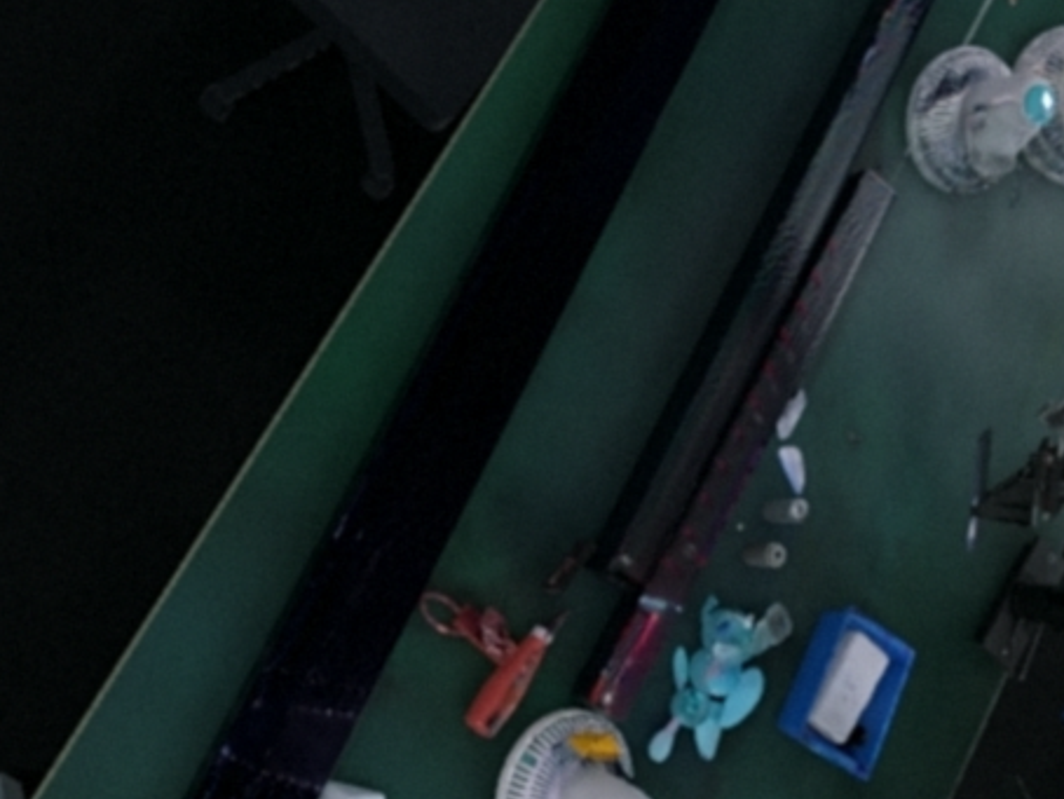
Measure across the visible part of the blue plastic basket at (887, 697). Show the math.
Physical size ≈ 20.2 cm
Opposite edges: (821, 754), (875, 623)
Size in the image = √((875 - 821)² + (754 - 623)²) = 142 px
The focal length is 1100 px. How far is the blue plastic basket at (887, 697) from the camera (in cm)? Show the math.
Depth = focal length · physical size / size in the image = 1100 · 20.2 / 142 = 156.5 cm
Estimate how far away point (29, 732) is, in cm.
192.3
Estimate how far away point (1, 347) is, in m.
1.935
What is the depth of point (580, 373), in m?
1.477
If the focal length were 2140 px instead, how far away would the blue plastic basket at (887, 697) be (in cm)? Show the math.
Depth = focal length · physical size / size in the image = 2140 · 20.2 / 142 = 304.4 cm
